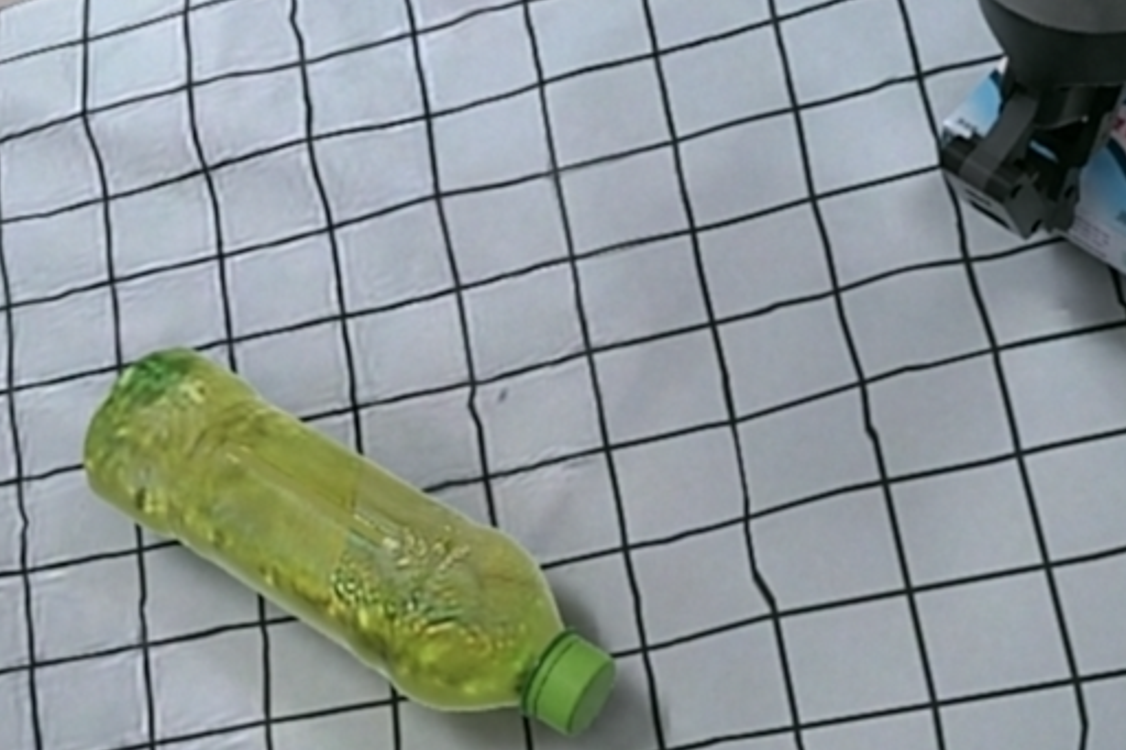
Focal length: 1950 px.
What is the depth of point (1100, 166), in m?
0.67
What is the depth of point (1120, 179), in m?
0.67
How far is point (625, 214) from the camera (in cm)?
74.3
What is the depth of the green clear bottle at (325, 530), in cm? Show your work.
Actual span: about 18.8 cm
Edge pixels: (107, 391), (540, 668)
Apparent span = sqrt((540 - 107)^2 + (668 - 391)^2) = 514 px
Distance = focal length * actual span / apparent span = 1950 * 18.8 / 514 = 71.3 cm
